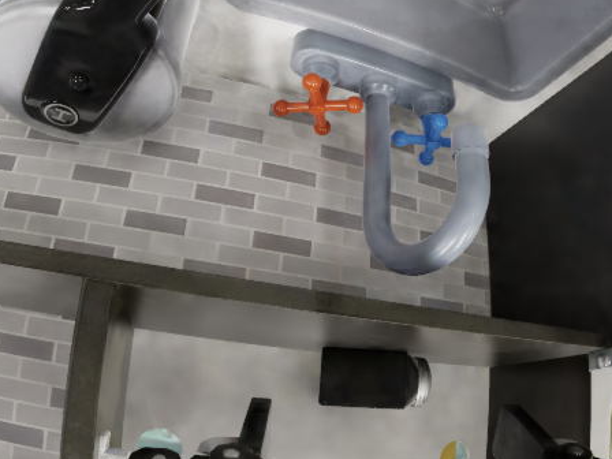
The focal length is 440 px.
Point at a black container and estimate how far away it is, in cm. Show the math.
Position in the image: (398, 384)
Endpoints: (319, 375), (431, 381)
Apparent span = sqrt((431 - 319)^2 + (381 - 375)^2) = 112 px
True span: about 6.7 cm
Distance from the camera = focal length * true span / apparent span = 440 * 6.7 / 112 = 26.3 cm
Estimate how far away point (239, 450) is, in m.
0.110
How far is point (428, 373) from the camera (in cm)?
25.2
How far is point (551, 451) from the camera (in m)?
0.114
